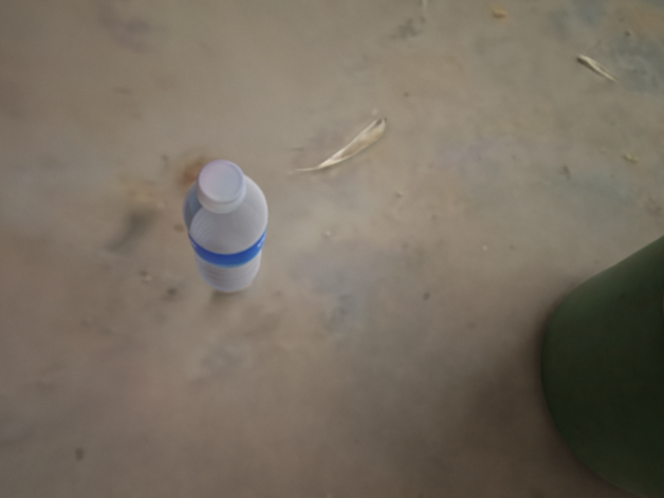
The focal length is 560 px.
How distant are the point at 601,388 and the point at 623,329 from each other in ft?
0.204

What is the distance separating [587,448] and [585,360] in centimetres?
10.0

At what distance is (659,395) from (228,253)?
1.082 ft

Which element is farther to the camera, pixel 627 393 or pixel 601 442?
pixel 601 442

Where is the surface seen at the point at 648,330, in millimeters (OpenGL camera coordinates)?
(233, -60, -410)

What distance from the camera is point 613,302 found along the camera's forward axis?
1.556ft

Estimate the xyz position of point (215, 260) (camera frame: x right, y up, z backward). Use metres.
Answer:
(-0.094, -0.009, -0.448)

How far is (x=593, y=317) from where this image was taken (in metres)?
0.501

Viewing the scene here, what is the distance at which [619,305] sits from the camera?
463 mm

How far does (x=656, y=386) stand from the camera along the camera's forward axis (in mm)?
401

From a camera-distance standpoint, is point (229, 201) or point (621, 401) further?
point (621, 401)

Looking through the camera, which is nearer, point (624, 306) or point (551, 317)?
point (624, 306)

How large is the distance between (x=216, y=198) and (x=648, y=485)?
0.431 meters

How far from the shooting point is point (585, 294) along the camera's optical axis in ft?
1.813

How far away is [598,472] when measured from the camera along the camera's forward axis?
552 millimetres

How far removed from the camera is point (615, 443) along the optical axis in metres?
0.477

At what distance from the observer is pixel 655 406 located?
406 mm

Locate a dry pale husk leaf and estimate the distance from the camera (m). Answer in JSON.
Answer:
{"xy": [375, 130], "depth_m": 0.643}
